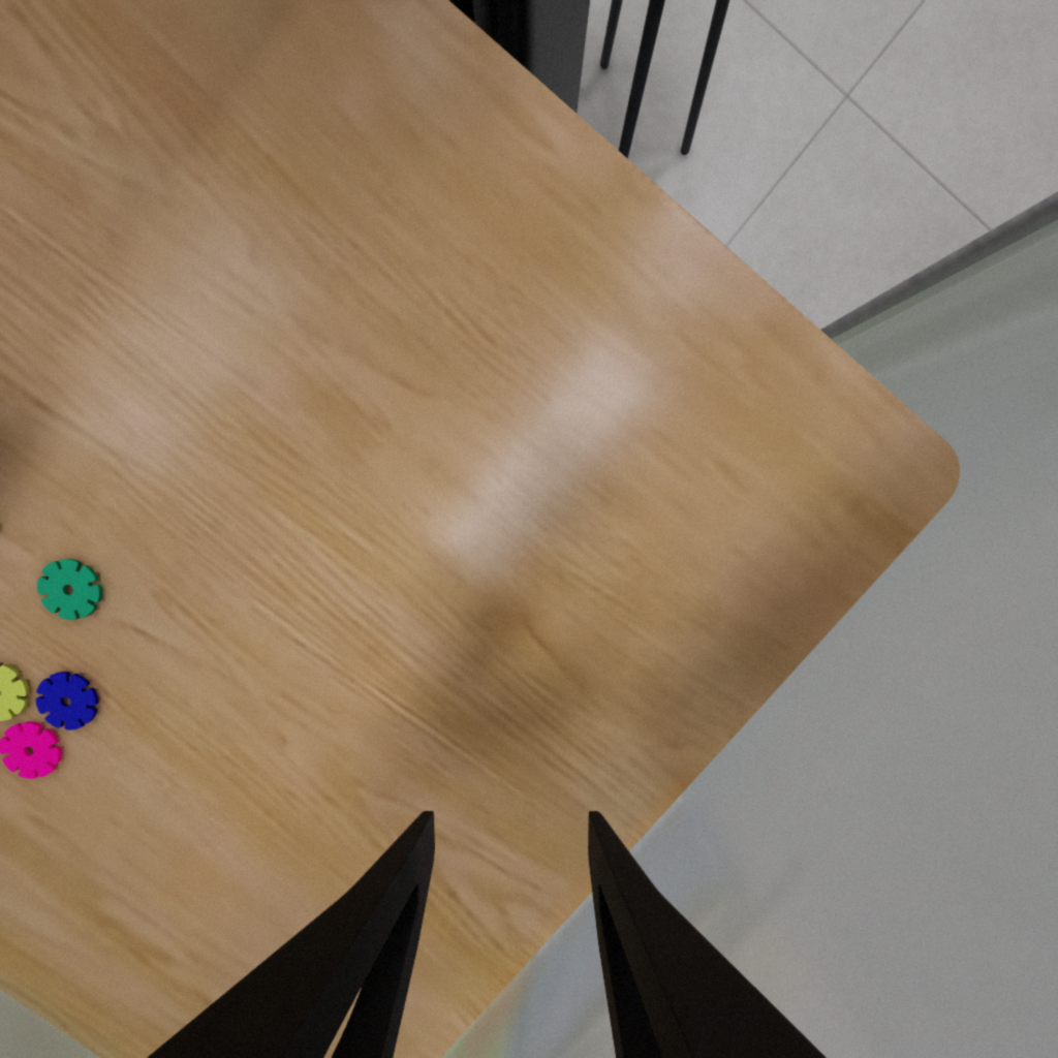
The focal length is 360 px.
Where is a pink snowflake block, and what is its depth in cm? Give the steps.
Pixel: (43, 760)
Endpoints: (24, 723), (36, 776)
Apparent size = √((36 - 24)² + (776 - 723)²) = 54 px
Physical size ≈ 3.2 cm
Distance from the camera = focal length · physical size / apparent size = 360 · 3.2 / 54 = 21.3 cm
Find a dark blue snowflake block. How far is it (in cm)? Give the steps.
Pixel: (71, 719)
Endpoints: (51, 674), (83, 726)
Apparent size = √((83 - 51)² + (726 - 674)²) = 61 px
Physical size ≈ 3.3 cm
Distance from the camera = focal length · physical size / apparent size = 360 · 3.3 / 61 = 19.5 cm
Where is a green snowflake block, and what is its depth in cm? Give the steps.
Pixel: (82, 607)
Endpoints: (69, 559), (69, 619)
Apparent size = 619 - 559 = 60 px
Physical size ≈ 3.3 cm
Distance from the camera = focal length · physical size / apparent size = 360 · 3.3 / 60 = 19.8 cm
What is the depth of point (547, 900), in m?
0.21
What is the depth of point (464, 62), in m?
0.17
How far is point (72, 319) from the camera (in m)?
0.18
